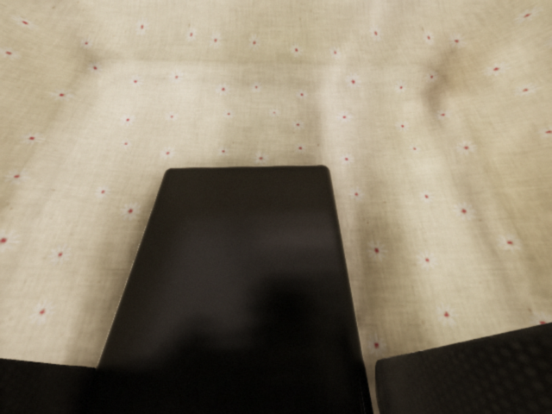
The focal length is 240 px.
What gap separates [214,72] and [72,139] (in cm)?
8.6

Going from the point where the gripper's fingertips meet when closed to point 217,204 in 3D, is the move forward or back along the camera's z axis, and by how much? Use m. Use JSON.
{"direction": "forward", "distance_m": 0.028}

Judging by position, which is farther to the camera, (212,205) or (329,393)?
(212,205)

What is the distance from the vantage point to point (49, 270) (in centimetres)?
9.9

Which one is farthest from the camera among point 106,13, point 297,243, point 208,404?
point 106,13

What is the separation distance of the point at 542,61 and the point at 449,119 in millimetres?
41

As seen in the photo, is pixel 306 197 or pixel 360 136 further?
pixel 360 136

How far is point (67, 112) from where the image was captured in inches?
4.99

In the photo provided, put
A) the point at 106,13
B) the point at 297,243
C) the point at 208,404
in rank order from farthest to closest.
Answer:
the point at 106,13 → the point at 297,243 → the point at 208,404

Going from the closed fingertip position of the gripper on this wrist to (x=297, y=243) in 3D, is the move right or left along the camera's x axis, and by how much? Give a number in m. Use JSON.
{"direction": "right", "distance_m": 0.020}

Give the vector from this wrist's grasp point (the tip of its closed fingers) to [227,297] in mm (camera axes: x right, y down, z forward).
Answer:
(-3, -14, 8)

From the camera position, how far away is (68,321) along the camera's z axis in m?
0.091

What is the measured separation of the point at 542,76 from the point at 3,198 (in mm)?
223

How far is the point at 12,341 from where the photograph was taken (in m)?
0.087

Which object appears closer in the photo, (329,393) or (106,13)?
(329,393)

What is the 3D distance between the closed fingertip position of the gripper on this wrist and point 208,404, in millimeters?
10

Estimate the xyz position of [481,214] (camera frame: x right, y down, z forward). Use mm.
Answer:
(96, 3, 111)

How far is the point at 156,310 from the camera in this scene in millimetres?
71

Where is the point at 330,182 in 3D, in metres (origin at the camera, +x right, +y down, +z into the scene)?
(0.023, -0.010, 0.098)

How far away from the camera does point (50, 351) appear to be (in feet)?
0.284

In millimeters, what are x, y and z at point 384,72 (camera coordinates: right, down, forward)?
(67, -83, 147)

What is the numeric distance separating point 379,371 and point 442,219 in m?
0.080

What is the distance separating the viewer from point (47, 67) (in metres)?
0.118

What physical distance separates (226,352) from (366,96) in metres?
0.154

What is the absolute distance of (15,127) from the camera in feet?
0.341

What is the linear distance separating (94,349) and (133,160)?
0.085 meters

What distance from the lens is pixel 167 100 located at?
0.143 metres
